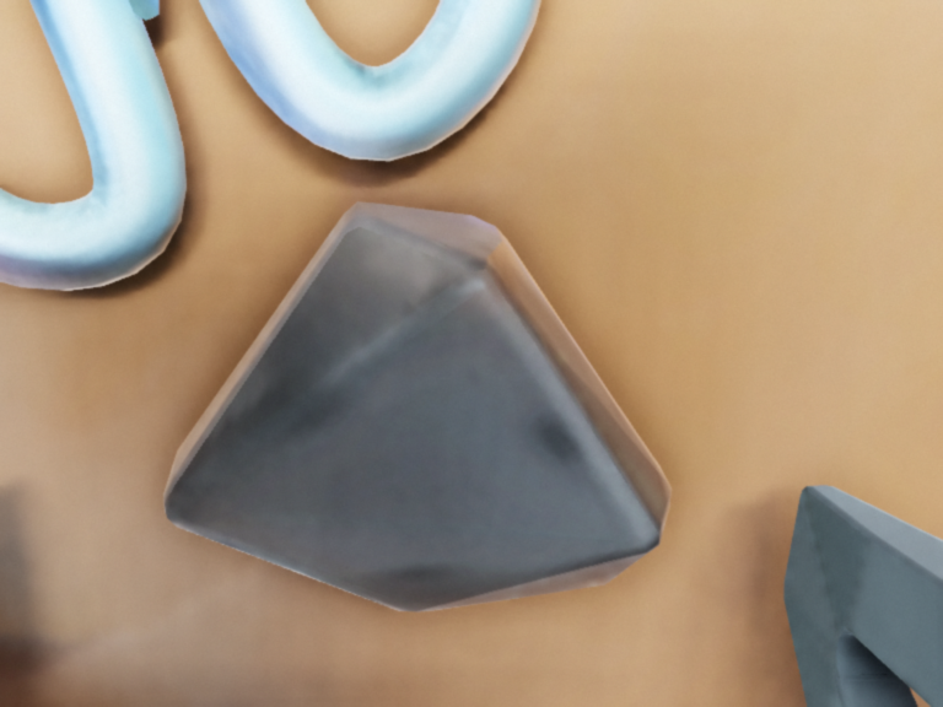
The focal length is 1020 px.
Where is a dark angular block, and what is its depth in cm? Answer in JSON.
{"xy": [400, 368], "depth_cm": 9.3}
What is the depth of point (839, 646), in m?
0.09
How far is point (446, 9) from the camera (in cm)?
9.1
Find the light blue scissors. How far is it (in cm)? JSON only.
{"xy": [37, 252], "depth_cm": 9.8}
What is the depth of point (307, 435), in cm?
9.7
